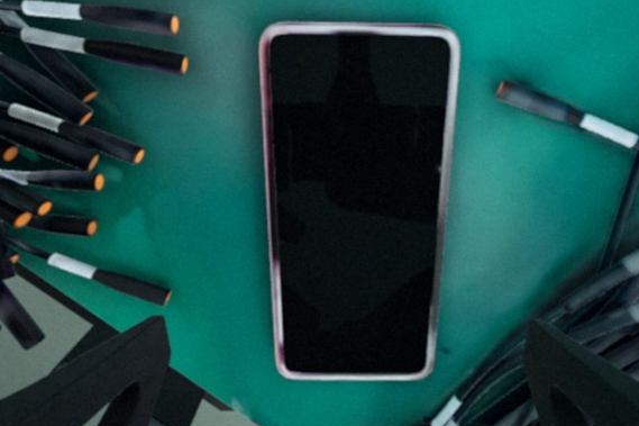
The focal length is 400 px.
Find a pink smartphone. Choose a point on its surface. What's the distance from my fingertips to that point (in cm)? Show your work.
Where the fingertips would meet: at (347, 336), depth ≈ 10.4 cm
Pink smartphone: at (381, 224), depth ≈ 17.1 cm
Ahead = object depth - fingertip depth = 17.1 - 10.4 = 6.7 cm
Right of the fingertips ≈ 1.2 cm
Down from the fingertips ≈ -1.8 cm
Total distance = sqrt(ahead^2 + right^2 + down^2) = sqrt(6.7^2 + 1.2^2 + (-1.8)^2) = 7.0 cm
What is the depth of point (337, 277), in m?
0.179
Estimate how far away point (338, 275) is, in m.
0.178
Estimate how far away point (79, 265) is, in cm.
17.8
